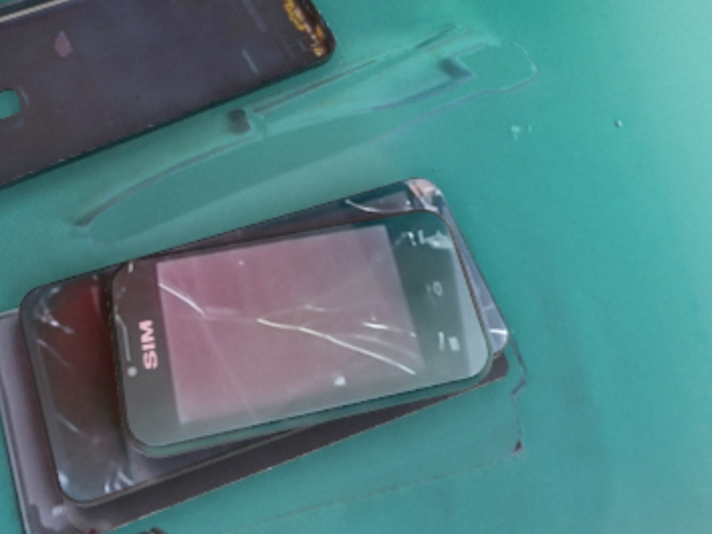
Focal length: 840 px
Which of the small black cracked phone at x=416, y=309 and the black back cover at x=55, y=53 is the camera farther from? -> the black back cover
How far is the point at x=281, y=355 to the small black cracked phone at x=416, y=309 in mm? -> approximately 46 millimeters
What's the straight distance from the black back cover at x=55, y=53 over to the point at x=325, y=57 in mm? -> approximately 107 millimeters
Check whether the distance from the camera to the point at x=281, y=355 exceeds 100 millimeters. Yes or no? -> yes
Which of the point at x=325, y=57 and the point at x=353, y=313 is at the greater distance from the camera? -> the point at x=325, y=57
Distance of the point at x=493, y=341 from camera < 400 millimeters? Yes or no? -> yes
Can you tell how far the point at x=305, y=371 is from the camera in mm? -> approximately 264 millimeters
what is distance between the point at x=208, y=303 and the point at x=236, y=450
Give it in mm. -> approximately 46 millimeters
